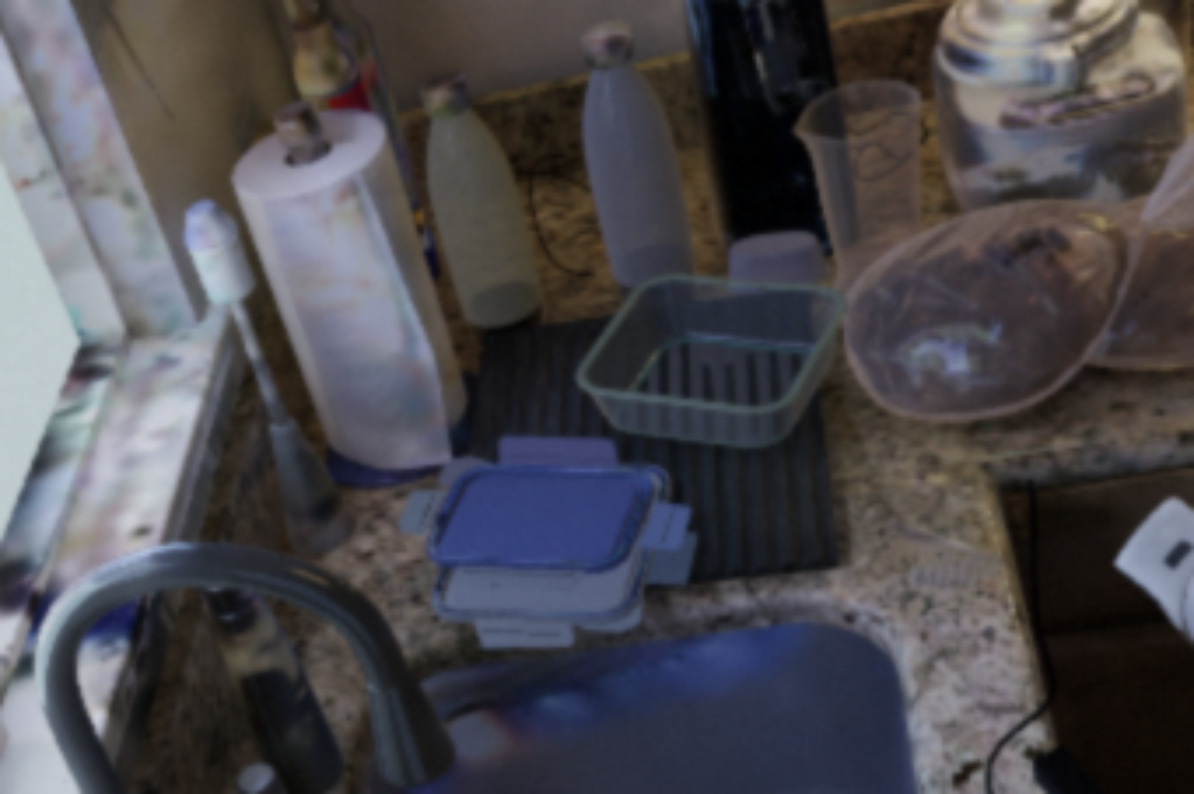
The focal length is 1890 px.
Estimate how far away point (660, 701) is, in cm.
156.7
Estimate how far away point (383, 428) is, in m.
1.71
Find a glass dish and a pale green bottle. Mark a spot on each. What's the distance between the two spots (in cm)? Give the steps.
Glass dish: at (649, 323), depth ≈ 174.4 cm
Pale green bottle: at (470, 232), depth ≈ 177.7 cm
Gap in the image plane ≈ 18.5 cm
Depth gap = 177.7 - 174.4 = 3.3 cm
Distance = √(gap in the image plane² + depth gap²) = √(18.5² + 3.3²) = 18.8 cm
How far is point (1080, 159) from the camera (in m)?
1.67
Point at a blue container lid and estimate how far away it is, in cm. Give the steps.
Position in the image: (572, 494)
Edge pixels: (403, 514), (689, 514)
Apparent span = 689 - 403 = 286 px
Real span ≈ 25.0 cm
Depth = focal length · real span / apparent span = 1890 · 25.0 / 286 = 165.2 cm
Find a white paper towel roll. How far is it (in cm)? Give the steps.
Position in the image: (341, 211)
Edge pixels: (297, 101), (420, 478)
Apparent span = √((420 - 297)² + (478 - 101)²) = 397 px
Real span ≈ 35.2 cm
Depth = focal length · real span / apparent span = 1890 · 35.2 / 397 = 167.6 cm
